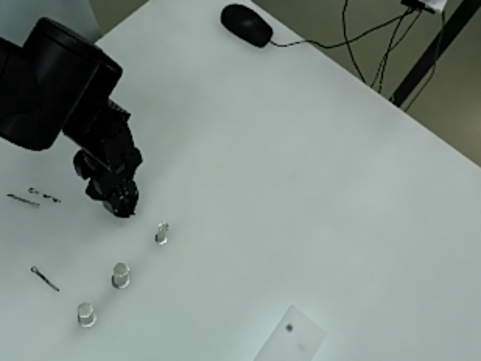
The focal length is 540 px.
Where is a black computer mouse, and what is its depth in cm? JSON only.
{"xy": [256, 27], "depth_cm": 107.0}
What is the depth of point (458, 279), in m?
0.939
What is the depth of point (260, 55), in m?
1.084
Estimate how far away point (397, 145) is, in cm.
104.8
